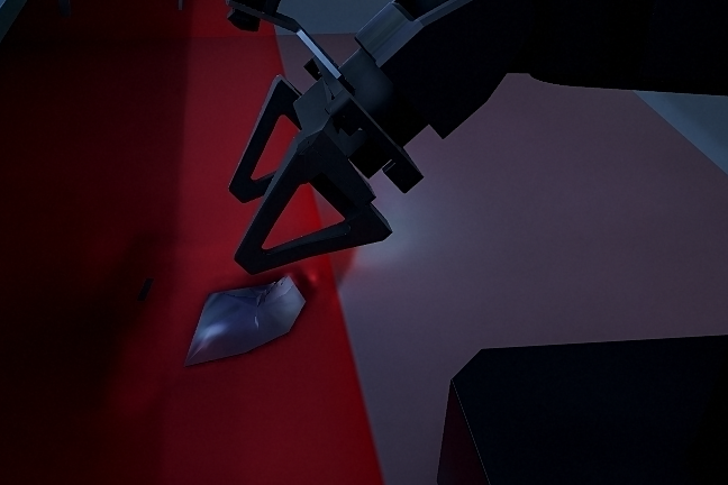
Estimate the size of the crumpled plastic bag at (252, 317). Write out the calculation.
True size: about 22.9 cm
Edge pixels: (195, 330), (303, 306)
Apparent size = sqrt((303 - 195)^2 + (330 - 306)^2) = 111 px
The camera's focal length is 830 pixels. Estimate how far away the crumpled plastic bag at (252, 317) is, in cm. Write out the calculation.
Depth = focal length * true size / apparent size = 830 * 22.9 / 111 = 171.2 cm
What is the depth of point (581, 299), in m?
1.72
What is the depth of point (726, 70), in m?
0.43
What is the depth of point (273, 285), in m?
1.69
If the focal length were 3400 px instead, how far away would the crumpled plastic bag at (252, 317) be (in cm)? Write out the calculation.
Depth = focal length * true size / apparent size = 3400 * 22.9 / 111 = 701.4 cm
